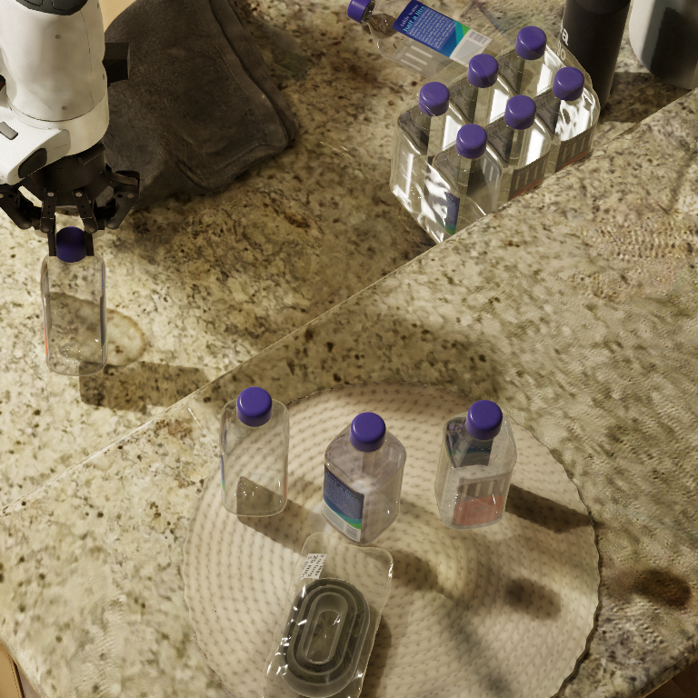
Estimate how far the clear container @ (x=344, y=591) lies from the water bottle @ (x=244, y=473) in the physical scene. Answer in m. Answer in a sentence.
The actual distance between the water bottle @ (x=244, y=473) and the clear container @ (x=344, y=591) is close to 0.14 metres.
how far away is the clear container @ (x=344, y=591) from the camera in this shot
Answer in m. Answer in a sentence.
The z-distance from the camera to the clear container @ (x=344, y=591) is 2.02 metres.
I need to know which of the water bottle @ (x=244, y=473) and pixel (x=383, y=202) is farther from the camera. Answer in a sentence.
Between the water bottle @ (x=244, y=473) and pixel (x=383, y=202), the greater distance from the camera belongs to pixel (x=383, y=202).
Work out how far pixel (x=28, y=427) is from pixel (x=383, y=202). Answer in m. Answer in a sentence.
A string stretched from pixel (x=28, y=427) to pixel (x=383, y=202) would measure 0.45 metres.
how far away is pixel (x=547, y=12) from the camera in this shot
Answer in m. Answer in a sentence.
The estimated depth of pixel (x=547, y=12) from the camera is 2.54 metres.
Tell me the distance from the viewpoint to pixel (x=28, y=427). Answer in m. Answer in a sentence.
The depth of pixel (x=28, y=427) is 2.27 metres.
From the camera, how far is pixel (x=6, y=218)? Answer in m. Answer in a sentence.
From the viewpoint of this photo, pixel (x=6, y=218) is 2.39 metres away.
